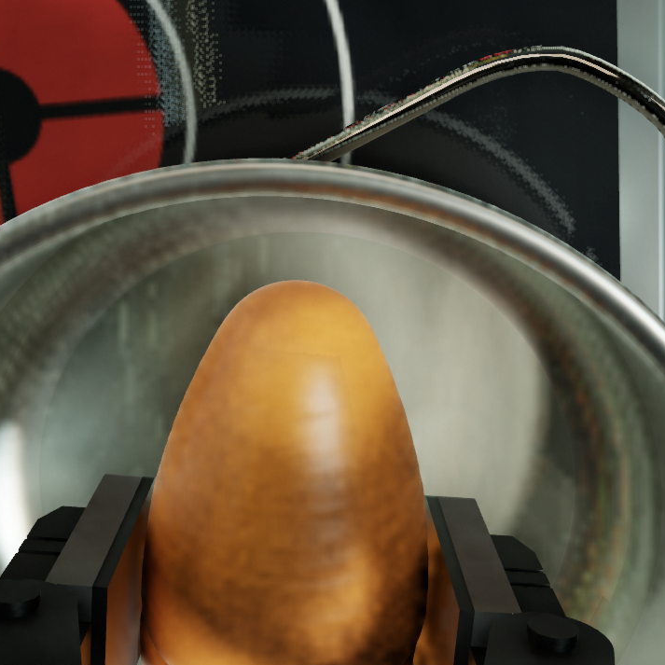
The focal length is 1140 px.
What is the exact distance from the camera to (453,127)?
16.8 centimetres

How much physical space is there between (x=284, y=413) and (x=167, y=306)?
64 mm

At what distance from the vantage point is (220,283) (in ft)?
0.573

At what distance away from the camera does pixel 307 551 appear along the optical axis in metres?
0.121

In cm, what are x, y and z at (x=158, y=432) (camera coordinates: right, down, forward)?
(-2.8, 1.6, 18.2)

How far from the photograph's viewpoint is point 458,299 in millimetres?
174

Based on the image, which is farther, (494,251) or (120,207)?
(494,251)

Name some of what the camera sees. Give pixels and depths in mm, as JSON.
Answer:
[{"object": "orange carrot", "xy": [306, 519], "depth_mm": 120}]

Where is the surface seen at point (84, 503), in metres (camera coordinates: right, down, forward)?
(-0.041, 0.028, 0.186)

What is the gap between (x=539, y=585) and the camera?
136mm

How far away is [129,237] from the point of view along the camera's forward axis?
0.562 ft

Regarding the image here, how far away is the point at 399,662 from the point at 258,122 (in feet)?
0.262

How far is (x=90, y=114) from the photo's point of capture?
16.9 centimetres

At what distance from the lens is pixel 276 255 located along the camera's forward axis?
17.3 cm

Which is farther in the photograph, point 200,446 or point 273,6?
point 273,6

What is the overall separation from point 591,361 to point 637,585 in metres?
0.036
